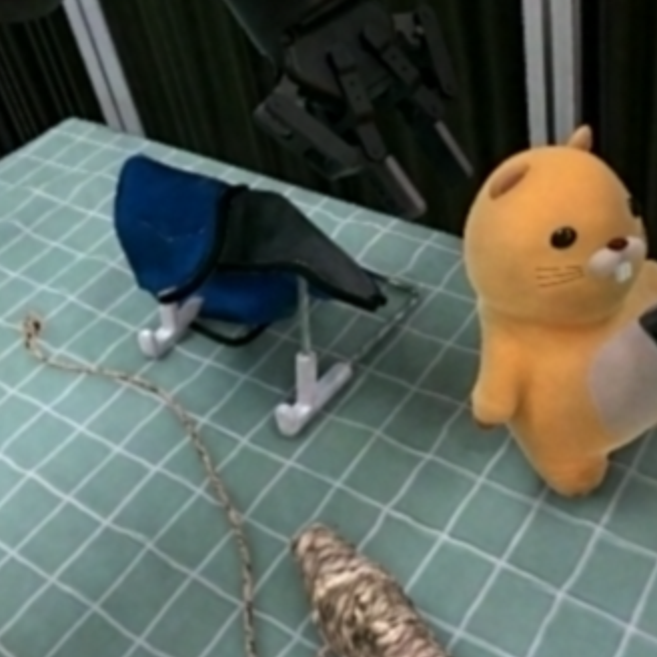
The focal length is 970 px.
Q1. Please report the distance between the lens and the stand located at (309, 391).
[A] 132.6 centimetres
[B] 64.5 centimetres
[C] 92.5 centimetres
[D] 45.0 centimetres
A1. B

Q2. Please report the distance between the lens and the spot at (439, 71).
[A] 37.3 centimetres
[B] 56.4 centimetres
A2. B

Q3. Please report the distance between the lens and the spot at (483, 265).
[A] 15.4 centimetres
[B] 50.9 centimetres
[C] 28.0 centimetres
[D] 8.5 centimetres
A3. B

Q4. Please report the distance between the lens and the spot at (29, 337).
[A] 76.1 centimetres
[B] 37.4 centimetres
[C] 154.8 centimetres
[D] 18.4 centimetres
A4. A

